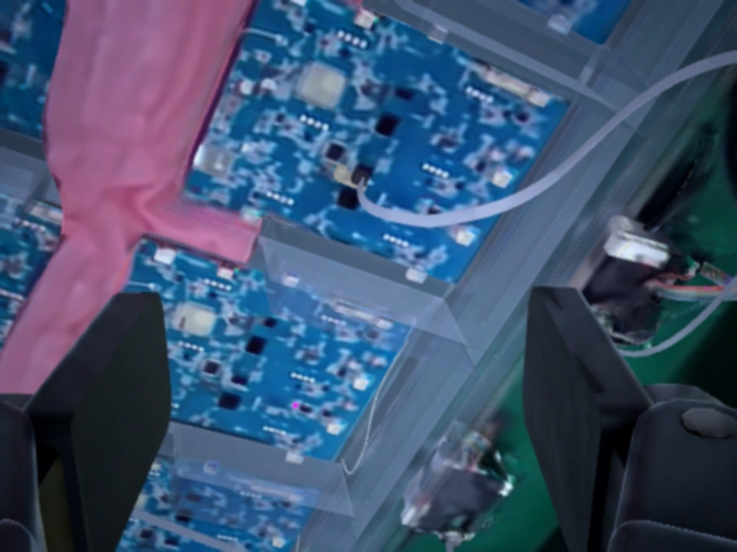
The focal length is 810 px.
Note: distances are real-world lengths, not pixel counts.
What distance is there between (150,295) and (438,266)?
0.985 feet

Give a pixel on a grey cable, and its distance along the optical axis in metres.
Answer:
(685, 72), 0.311 metres

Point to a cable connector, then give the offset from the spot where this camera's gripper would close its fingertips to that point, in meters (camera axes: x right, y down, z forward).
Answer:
(347, 177), offset (-0.006, -0.054, 0.240)

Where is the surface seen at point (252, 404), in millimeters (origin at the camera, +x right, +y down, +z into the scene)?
(-63, 70, 438)

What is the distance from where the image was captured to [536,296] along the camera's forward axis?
0.371 feet

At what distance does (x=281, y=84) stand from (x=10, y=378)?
0.638 ft

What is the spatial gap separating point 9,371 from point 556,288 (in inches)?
13.50

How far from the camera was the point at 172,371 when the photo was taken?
420 mm

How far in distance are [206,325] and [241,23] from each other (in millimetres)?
150

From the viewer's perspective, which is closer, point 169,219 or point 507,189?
point 169,219

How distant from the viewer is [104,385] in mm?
92

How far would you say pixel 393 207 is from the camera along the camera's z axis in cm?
38.4

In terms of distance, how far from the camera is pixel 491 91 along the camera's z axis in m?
0.355

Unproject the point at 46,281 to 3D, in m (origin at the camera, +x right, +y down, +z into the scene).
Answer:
(-0.144, 0.002, 0.364)

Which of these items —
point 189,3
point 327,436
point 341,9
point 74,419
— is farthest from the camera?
point 327,436

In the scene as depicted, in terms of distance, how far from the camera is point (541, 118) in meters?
0.365

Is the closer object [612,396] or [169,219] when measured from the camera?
[612,396]

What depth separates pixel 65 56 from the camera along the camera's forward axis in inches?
12.26

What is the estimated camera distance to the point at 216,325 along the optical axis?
40.7cm
